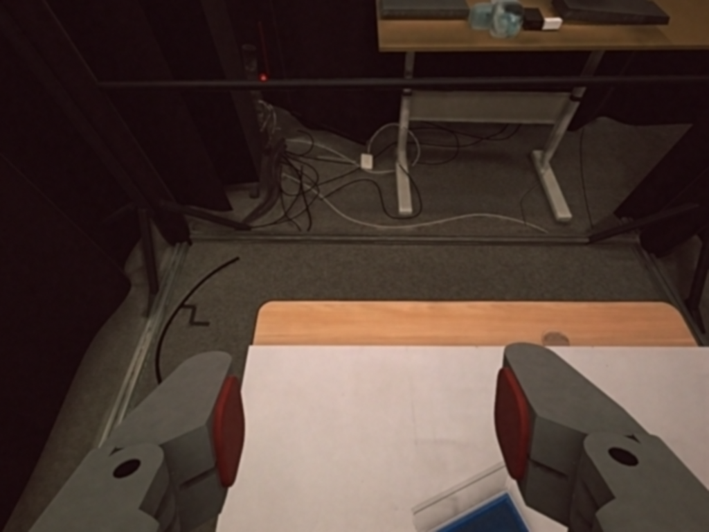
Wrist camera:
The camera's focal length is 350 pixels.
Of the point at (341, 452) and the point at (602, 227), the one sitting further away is the point at (602, 227).
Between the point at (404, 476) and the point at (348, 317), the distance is 0.3 m.
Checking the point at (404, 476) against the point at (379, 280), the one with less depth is the point at (404, 476).
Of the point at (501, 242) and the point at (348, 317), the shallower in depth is the point at (348, 317).
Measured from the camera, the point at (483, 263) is 1.4 m away.
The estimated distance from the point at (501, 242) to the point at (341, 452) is 1.2 m.
